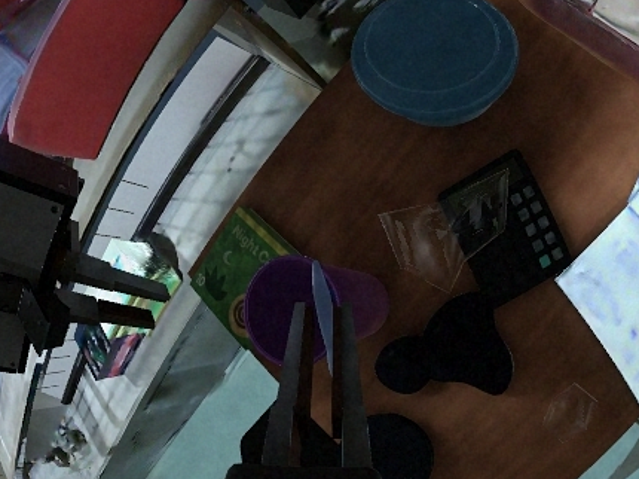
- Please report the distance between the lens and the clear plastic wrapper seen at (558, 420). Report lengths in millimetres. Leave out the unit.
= 306
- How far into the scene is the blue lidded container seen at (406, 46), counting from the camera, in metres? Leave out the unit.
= 0.361
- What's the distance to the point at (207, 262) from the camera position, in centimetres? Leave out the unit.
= 50.5
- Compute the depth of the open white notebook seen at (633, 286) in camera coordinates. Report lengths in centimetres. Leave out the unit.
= 29.7
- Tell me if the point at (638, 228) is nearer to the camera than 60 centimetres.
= Yes.
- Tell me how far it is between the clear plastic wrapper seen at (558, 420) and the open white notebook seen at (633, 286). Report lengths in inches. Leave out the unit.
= 6.7
